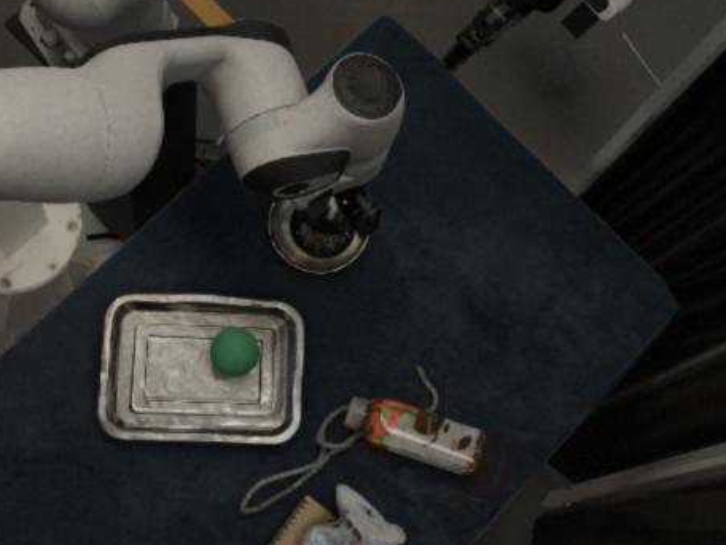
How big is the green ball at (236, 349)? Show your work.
Actual size ~ 6.2 cm
Edge pixels: (217, 369), (252, 334)
Size in the image = sqrt((252 - 217)**2 + (369 - 334)**2) = 49 px
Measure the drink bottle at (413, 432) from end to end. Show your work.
Actual size ~ 15.7 cm
Edge pixels: (363, 416), (480, 455)
Size in the image = sqrt((480 - 363)**2 + (455 - 416)**2) = 123 px
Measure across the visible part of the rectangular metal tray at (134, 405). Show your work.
Actual size ~ 25.7 cm
Edge pixels: (100, 365), (303, 371)
Size in the image = sqrt((303 - 100)**2 + (371 - 365)**2) = 203 px
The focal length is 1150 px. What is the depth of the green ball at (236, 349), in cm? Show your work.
Depth = focal length * actual size / size in the image = 1150 * 6.2 / 49 = 145.5 cm
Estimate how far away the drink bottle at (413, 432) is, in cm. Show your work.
Depth = focal length * actual size / size in the image = 1150 * 15.7 / 123 = 146.8 cm
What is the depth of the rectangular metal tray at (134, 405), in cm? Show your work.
Depth = focal length * actual size / size in the image = 1150 * 25.7 / 203 = 145.6 cm
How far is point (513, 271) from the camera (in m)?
1.591
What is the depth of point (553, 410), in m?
1.548
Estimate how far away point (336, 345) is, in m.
1.525
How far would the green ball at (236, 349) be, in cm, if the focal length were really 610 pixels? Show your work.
Depth = focal length * actual size / size in the image = 610 * 6.2 / 49 = 77.2 cm
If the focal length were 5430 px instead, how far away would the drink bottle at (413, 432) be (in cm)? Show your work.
Depth = focal length * actual size / size in the image = 5430 * 15.7 / 123 = 693.1 cm
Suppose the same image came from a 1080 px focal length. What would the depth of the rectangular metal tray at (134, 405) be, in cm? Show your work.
Depth = focal length * actual size / size in the image = 1080 * 25.7 / 203 = 136.7 cm
